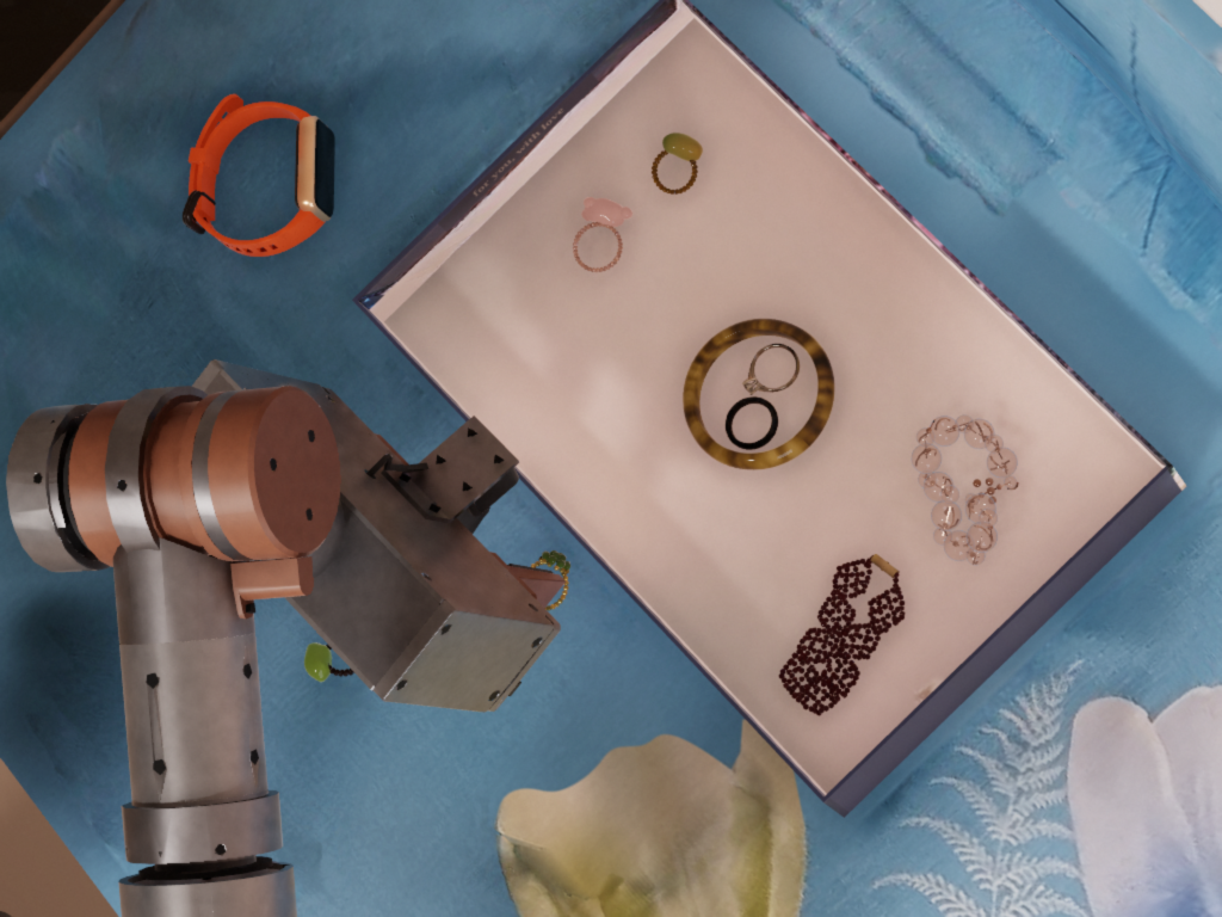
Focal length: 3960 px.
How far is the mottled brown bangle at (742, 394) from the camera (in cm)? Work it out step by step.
True size ≈ 6.4 cm
Opposite edges: (682, 394), (834, 394)
Size in pixels = 834 - 682 = 152 px
Depth = focal length * true size / size in pixels = 3960 * 6.4 / 152 = 166.7 cm
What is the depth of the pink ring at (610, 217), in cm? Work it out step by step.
True size ≈ 3.1 cm
Opposite edges: (592, 272), (610, 199)
Size in pixels = sqrt((610 - 592)^2 + (272 - 199)^2) = 75 px
Depth = focal length * true size / size in pixels = 3960 * 3.1 / 75 = 163.7 cm
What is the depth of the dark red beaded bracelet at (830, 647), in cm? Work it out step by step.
True size ≈ 6.6 cm
Opposite edges: (793, 698), (891, 565)
Size in pixels = sqrt((891 - 793)^2 + (698 - 565)^2) = 165 px
Depth = focal length * true size / size in pixels = 3960 * 6.6 / 165 = 158.4 cm
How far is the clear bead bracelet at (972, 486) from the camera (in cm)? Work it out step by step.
True size ≈ 3.3 cm
Opposite edges: (929, 499), (1010, 475)
Size in pixels = sqrt((1010 - 929)^2 + (499 - 475)^2) = 84 px
Depth = focal length * true size / size in pixels = 3960 * 3.3 / 84 = 155.6 cm
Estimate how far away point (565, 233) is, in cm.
167.2
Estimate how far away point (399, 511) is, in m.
1.473
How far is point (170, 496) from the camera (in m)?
1.283
